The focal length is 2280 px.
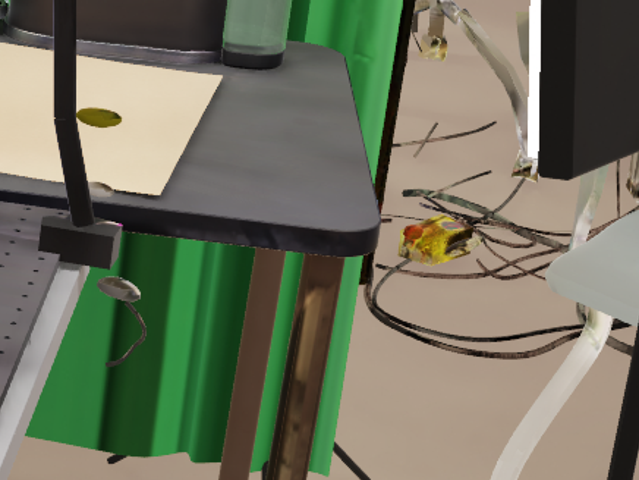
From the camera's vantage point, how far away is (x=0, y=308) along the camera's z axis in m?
1.825

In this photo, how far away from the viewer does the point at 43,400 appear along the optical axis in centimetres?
306.1

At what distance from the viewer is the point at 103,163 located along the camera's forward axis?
223.4 centimetres

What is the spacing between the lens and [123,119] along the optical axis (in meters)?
2.382

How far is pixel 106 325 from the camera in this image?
301.4 centimetres

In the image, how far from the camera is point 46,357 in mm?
1785

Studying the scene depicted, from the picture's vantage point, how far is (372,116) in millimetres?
2941

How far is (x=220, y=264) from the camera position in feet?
9.803

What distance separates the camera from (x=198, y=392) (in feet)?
10.050
